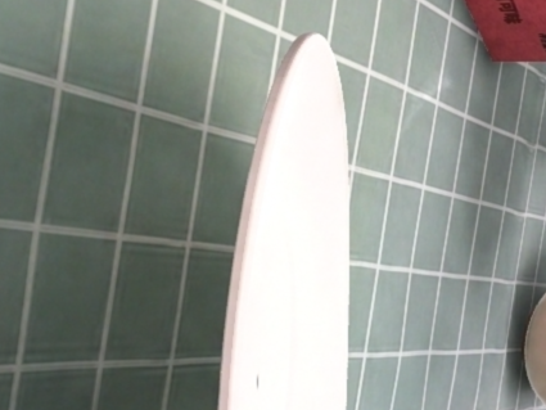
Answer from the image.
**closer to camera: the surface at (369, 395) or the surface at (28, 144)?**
The surface at (28, 144)

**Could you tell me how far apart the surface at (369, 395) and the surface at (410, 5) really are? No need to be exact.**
21 centimeters

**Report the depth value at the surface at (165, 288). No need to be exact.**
36 centimeters

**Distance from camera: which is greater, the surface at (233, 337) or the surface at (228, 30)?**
The surface at (228, 30)

